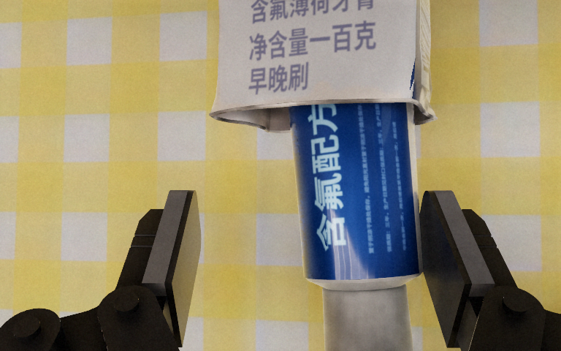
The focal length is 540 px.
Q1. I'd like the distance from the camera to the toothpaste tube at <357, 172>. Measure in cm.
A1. around 13.7 cm

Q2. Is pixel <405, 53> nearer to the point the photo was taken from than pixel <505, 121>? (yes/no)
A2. yes

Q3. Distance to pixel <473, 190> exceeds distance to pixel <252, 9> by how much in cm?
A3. around 12.0 cm

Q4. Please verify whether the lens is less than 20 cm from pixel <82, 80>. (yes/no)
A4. no

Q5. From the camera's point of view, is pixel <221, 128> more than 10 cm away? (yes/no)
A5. yes

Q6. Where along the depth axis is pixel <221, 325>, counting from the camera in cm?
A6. around 28.0 cm

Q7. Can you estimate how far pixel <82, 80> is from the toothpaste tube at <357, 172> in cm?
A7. around 21.6 cm

